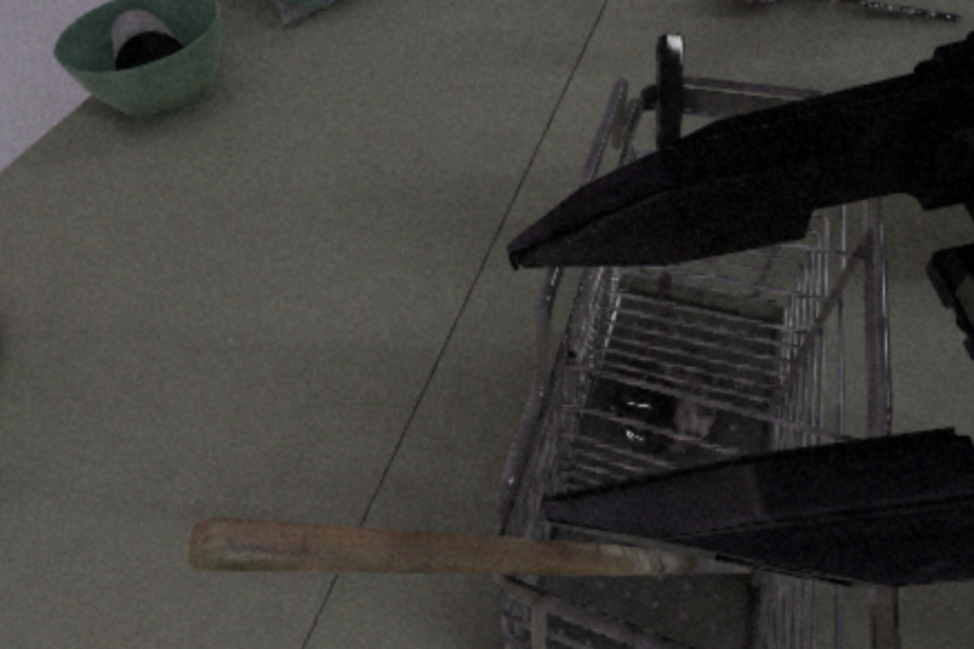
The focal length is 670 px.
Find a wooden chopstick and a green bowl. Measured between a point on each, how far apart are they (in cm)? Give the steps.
Wooden chopstick: pixel (321, 550), depth ≈ 11.1 cm
Green bowl: pixel (199, 58), depth ≈ 52.9 cm
Difference across the image ≈ 25.9 cm
Depth difference = 52.9 - 11.1 = 41.8 cm
Distance = sqrt(difference across the image^2 + depth difference^2) = sqrt(25.9^2 + 41.8^2) = 49.2 cm
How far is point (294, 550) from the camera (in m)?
0.11
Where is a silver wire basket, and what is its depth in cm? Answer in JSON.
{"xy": [714, 336], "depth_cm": 33.3}
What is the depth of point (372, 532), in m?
0.12
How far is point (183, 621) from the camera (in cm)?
29.1
